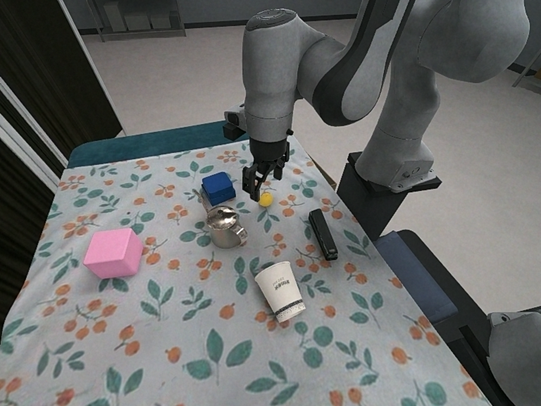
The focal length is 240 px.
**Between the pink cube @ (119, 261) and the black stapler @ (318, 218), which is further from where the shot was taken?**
Between the black stapler @ (318, 218) and the pink cube @ (119, 261), the more distant from the lens is the black stapler.

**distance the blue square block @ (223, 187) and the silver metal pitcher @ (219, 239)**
The blue square block @ (223, 187) and the silver metal pitcher @ (219, 239) are 0.149 m apart.

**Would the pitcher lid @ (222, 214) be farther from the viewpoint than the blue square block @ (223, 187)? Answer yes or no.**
no

